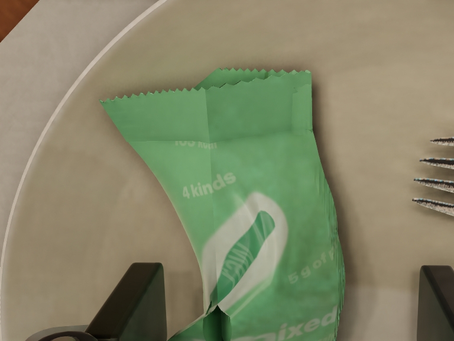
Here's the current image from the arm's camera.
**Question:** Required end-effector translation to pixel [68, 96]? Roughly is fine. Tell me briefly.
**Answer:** Approximately 5 centimetres left, 5 centimetres up and 1 centimetre forward.

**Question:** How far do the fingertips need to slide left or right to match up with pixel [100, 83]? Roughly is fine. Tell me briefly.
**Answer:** 5 centimetres left, more or less.

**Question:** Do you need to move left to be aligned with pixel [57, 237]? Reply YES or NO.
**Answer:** YES

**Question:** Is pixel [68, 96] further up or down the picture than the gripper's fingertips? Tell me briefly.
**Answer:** Pixel [68, 96] is further up in the picture.

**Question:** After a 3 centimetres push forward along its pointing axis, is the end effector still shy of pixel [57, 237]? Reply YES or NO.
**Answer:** NO

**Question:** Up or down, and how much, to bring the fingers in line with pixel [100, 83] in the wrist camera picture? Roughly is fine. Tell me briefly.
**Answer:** Should be 5 centimetres up.

